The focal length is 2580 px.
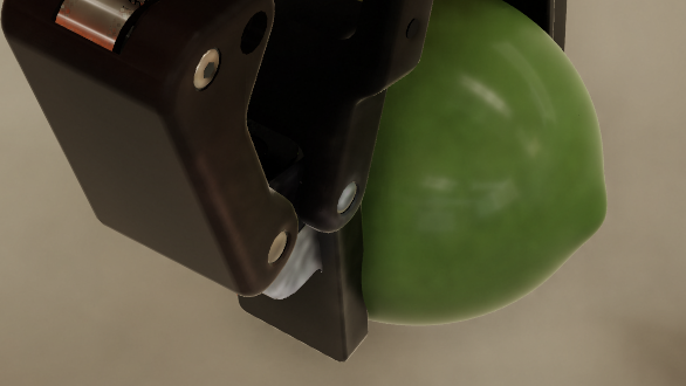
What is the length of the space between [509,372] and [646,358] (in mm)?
24

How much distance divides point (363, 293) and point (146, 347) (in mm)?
65

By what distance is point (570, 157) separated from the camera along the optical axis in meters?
0.395

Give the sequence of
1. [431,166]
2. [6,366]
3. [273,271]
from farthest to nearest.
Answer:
[6,366], [431,166], [273,271]

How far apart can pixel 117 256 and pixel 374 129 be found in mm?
107

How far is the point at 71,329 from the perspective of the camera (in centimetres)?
45.3

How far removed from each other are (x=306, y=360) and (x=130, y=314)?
0.033 m

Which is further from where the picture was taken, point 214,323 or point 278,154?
point 214,323

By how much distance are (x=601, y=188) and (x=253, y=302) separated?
2.28 inches

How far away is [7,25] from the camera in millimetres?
321

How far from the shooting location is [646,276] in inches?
18.03

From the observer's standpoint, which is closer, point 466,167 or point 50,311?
point 466,167

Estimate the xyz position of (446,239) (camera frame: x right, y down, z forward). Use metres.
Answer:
(0.016, 0.007, 0.389)

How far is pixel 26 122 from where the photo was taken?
484 mm

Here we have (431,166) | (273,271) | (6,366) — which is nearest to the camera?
(273,271)

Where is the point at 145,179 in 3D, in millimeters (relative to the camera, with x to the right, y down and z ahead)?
(-26, -2, 337)

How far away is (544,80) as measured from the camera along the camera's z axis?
396mm

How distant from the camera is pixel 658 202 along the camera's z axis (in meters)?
0.469

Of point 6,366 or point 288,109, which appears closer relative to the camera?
point 288,109

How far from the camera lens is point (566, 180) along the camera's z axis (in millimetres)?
394

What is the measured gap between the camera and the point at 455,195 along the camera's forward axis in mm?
387

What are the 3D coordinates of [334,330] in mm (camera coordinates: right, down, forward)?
(-1, 21, 400)

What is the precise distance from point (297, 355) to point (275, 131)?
9.1 cm
